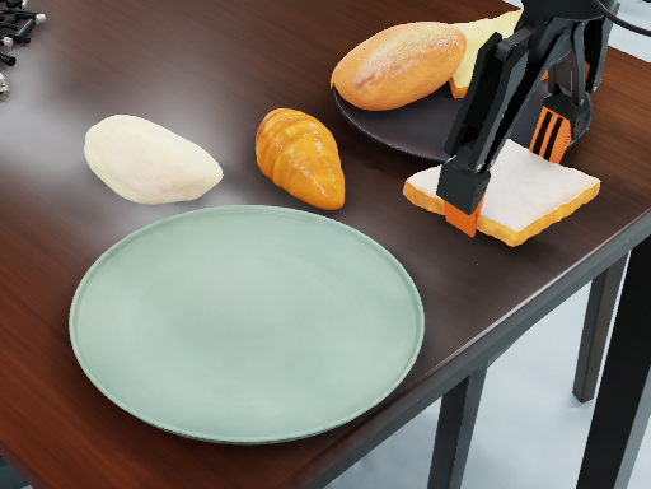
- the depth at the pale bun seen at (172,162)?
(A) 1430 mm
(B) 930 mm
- B
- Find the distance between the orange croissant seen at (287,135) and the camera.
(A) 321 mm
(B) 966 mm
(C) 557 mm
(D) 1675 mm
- B
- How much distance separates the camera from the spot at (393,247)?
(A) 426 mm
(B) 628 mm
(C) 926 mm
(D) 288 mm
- C
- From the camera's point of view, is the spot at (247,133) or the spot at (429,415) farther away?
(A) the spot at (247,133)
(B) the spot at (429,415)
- B
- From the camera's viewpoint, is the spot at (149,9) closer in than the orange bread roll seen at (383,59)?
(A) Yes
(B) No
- B
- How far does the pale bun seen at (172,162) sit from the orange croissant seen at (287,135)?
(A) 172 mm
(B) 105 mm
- B
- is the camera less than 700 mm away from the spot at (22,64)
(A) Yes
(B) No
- B
